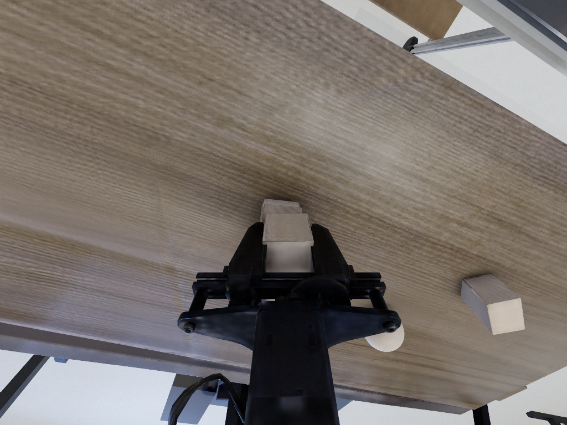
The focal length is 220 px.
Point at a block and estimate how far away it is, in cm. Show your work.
Pixel: (503, 319)
Edge pixels: (478, 317), (510, 289)
Size in pixels = √((510 − 478)² + (317 − 289)²) = 43 px
Actual size ≈ 4.0 cm
Depth = focal length × actual size ÷ size in pixels = 220 × 4.0 ÷ 43 = 20.5 cm
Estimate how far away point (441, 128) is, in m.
0.159
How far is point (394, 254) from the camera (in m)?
0.221
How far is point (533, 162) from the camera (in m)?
0.174
